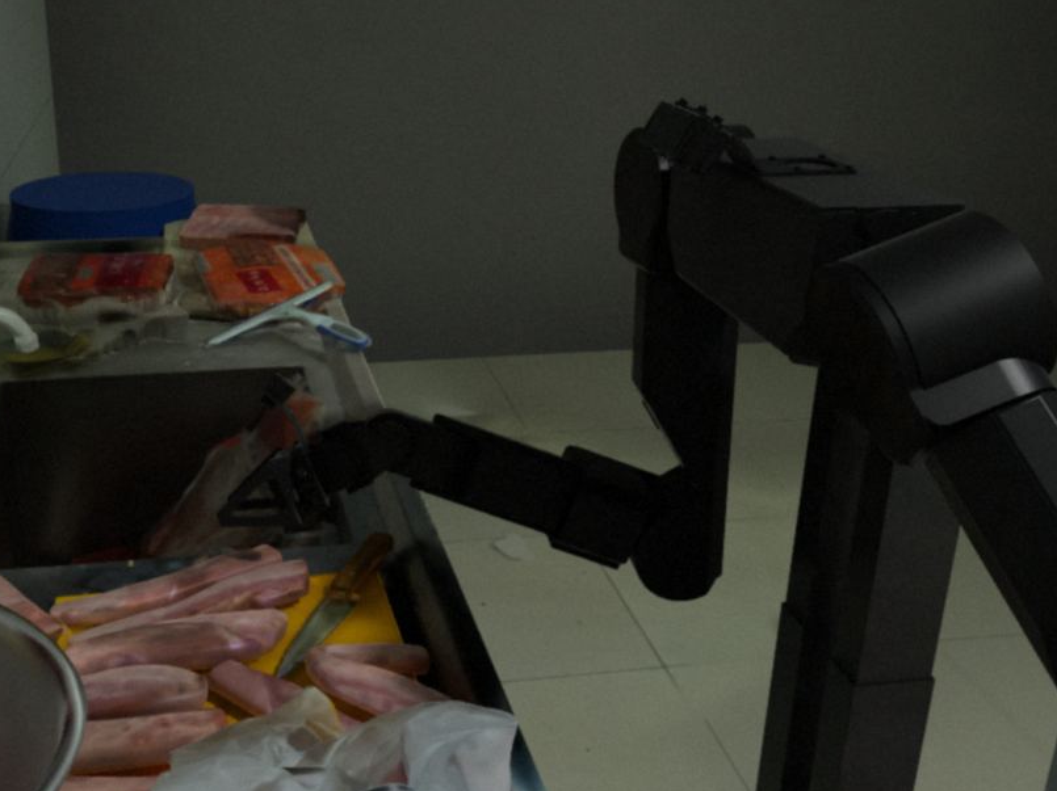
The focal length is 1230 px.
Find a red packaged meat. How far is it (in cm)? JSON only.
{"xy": [93, 287], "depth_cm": 192.0}
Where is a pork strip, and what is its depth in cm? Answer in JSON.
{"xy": [349, 682], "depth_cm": 100.1}
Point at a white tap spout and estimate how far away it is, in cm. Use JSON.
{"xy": [24, 331], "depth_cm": 145.8}
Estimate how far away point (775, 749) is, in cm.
122.0
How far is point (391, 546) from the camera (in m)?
1.266
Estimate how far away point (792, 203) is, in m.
0.867
